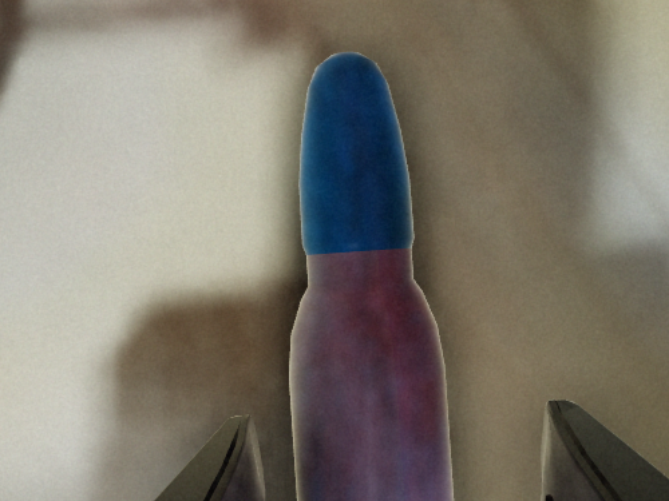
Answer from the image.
Q1. Depth to the glue bottle near (352, 357), please. (Unit: centimeters) Return JSON.
A1. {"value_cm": 9.3}

Q2. Depth of the spot at pixel (497, 43) from the viewer in centimeters? Return JSON.
A2. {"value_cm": 11.9}

Q3. depth of the spot at pixel (499, 223)
(Unit: centimeters) Return JSON.
A3. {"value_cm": 11.9}

Q4. The glue bottle near (352, 357) to the spot at pixel (499, 223), how far in centimeters? Return JSON.
A4. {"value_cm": 4.1}

